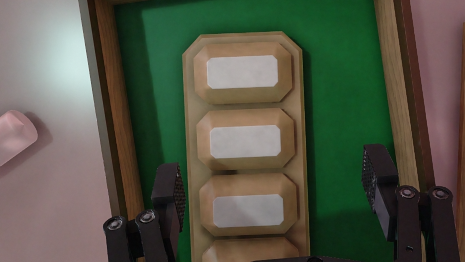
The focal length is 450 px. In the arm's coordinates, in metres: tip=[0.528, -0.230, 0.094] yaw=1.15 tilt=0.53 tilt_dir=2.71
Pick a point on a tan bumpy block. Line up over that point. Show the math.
Tan bumpy block: pixel (248, 137)
Spot straight below the gripper: (269, 163)
Gap right in the image ≈ -0.008 m
Gap up in the image ≈ 0.014 m
Image right, in the arm's axes = (cos(yaw), sin(yaw)) = (cos(1.15), sin(1.15)) = (0.408, 0.913)
Image up, in the arm's axes = (-sin(yaw), cos(yaw)) = (-0.913, 0.408)
Move = gap right · image right + gap up · image up = -0.008 · (0.408, 0.913) + 0.014 · (-0.913, 0.408) = (-0.016, -0.002) m
Goal = tip + move = (0.528, -0.230) + (-0.016, -0.002) = (0.512, -0.232) m
Length of the move = √((-0.016)² + (-0.002)²) = 0.016 m
Lined up to begin with (within 0.02 m)? 0.016 < 0.02, so yes
